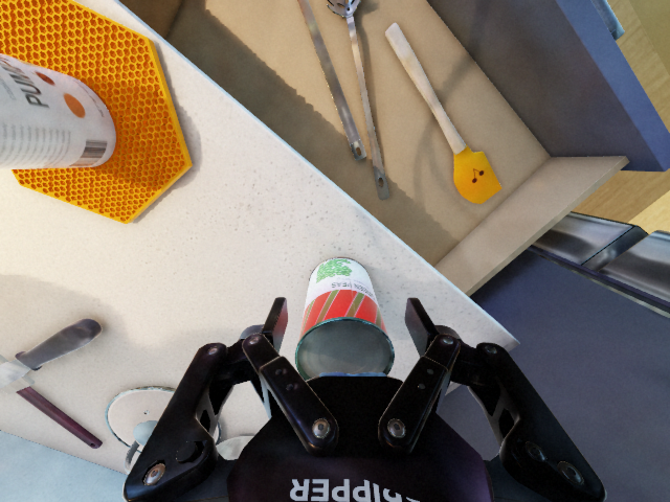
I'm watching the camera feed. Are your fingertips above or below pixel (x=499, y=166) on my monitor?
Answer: below
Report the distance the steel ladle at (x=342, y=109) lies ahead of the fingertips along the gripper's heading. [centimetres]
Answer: approx. 28.1 centimetres
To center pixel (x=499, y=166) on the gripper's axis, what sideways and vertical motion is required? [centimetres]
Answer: 28.7 centimetres to the right, 8.5 centimetres up
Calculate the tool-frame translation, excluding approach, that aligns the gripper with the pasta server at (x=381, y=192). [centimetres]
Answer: 7.8 centimetres to the right, 3.9 centimetres up
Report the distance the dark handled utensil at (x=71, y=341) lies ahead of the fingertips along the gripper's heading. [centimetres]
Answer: approx. 6.6 centimetres
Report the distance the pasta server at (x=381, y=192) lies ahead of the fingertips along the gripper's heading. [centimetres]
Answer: approx. 28.2 centimetres
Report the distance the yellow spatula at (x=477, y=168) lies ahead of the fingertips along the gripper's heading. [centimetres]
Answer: approx. 27.8 centimetres
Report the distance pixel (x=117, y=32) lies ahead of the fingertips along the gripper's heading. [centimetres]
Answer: approx. 8.5 centimetres
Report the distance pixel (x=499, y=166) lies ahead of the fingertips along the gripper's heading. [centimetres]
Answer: approx. 28.7 centimetres
